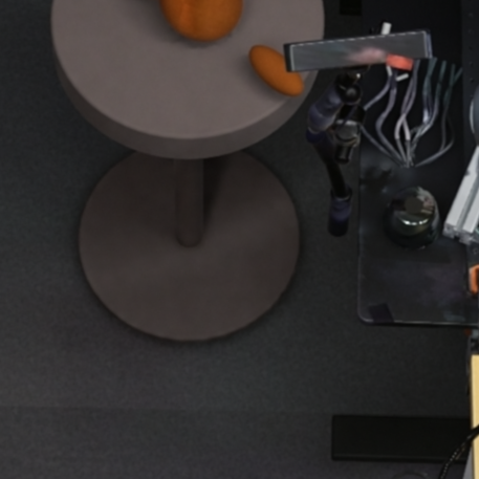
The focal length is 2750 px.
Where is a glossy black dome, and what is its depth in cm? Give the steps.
Pixel: (408, 218)
Opposite edges: (411, 186), (411, 250)
Span in the image = 250 - 186 = 64 px
Actual span ≈ 8.7 cm
Distance = focal length * actual span / span in the image = 2750 * 8.7 / 64 = 373.8 cm
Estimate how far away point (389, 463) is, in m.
4.290
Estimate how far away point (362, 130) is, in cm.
372.4
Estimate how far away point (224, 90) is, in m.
3.754
